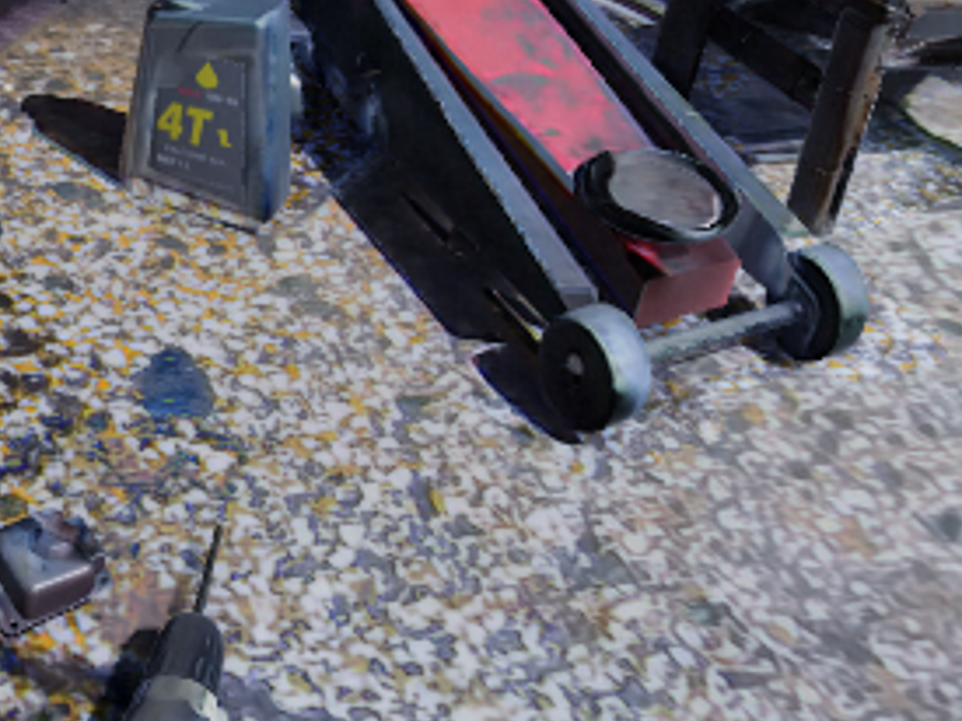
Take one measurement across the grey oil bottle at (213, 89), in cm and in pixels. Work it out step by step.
True size ~ 11.6 cm
Edge pixels: (136, 76), (289, 103)
Size in pixels = sqrt((289 - 136)**2 + (103 - 76)**2) = 155 px
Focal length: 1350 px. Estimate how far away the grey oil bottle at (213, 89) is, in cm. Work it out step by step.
Depth = focal length * true size / size in pixels = 1350 * 11.6 / 155 = 101.0 cm
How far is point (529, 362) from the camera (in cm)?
96.9
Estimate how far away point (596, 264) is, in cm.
98.1
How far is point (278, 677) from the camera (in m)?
0.73
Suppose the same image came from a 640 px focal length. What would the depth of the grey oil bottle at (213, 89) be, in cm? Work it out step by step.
Depth = focal length * true size / size in pixels = 640 * 11.6 / 155 = 47.9 cm
